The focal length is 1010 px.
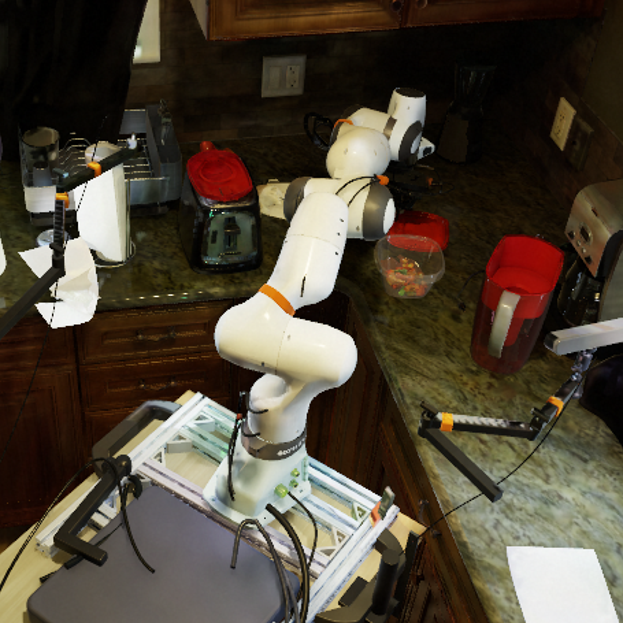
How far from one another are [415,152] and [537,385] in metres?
0.610

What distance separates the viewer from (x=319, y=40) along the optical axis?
2670mm

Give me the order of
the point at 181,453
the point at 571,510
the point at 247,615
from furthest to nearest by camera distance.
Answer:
the point at 181,453 > the point at 571,510 > the point at 247,615

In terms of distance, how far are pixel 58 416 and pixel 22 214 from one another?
511 millimetres

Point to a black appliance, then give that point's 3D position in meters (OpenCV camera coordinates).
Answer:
(232, 230), at (-0.179, -0.182, 2.262)

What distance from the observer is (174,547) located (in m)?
1.854

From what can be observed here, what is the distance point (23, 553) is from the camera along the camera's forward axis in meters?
1.871

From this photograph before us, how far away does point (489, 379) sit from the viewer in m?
2.174

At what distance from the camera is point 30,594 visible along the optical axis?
175.5cm

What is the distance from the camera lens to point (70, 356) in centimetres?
236.8

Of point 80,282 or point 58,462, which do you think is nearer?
point 80,282

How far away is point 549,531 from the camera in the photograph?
74.39 inches

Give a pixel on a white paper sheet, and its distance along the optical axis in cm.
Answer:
(571, 579), 181.3 cm

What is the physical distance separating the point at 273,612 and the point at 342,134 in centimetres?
92.6

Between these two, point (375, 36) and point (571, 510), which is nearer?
point (571, 510)

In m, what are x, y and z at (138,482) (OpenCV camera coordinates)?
(-0.336, 0.333, 1.955)

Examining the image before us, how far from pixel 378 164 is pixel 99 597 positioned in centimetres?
96.5

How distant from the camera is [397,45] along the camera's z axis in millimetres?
2745

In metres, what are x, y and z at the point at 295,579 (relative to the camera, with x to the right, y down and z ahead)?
(-0.030, 0.482, 1.826)

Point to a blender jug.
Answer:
[468,77]
